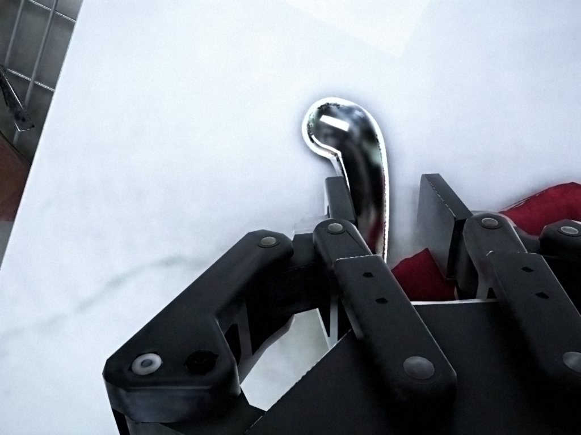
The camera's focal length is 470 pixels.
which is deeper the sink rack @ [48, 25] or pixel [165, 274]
the sink rack @ [48, 25]

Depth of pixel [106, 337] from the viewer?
21.1 cm

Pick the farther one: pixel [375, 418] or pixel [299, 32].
pixel [299, 32]

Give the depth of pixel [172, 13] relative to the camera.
17.2 cm

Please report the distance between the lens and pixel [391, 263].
19.7 cm

